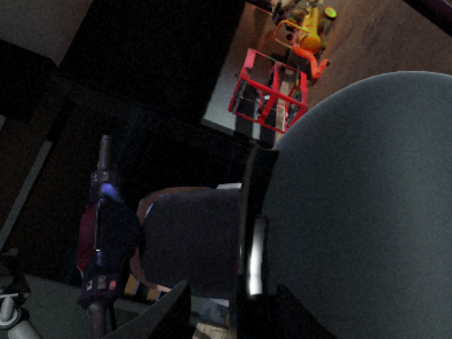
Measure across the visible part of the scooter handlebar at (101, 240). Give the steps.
True size ~ 16.5 cm
Endpoints: (79, 238), (138, 244)
Size in the image = sqrt((138 - 79)**2 + (244 - 238)**2) = 59 px
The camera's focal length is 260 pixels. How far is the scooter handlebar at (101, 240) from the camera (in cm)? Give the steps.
Depth = focal length * true size / size in the image = 260 * 16.5 / 59 = 72.7 cm
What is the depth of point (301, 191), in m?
0.167
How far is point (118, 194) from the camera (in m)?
0.824
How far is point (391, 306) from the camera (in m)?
0.098
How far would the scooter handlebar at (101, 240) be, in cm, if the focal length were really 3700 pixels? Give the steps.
Depth = focal length * true size / size in the image = 3700 * 16.5 / 59 = 1034.7 cm
